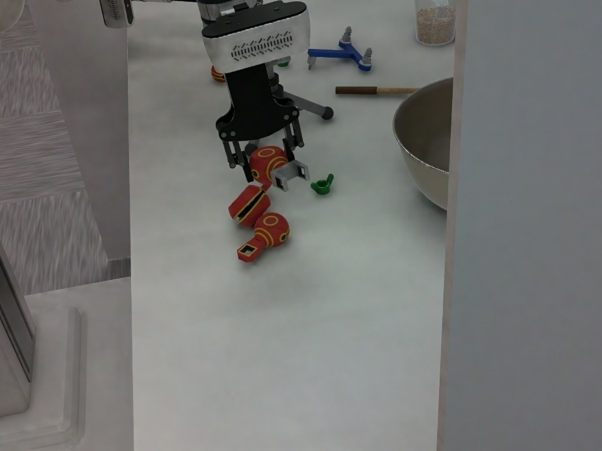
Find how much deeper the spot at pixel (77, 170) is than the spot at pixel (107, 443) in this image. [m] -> 1.14 meters
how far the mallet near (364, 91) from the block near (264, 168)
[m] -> 0.33 meters
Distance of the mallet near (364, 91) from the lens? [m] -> 1.16 meters
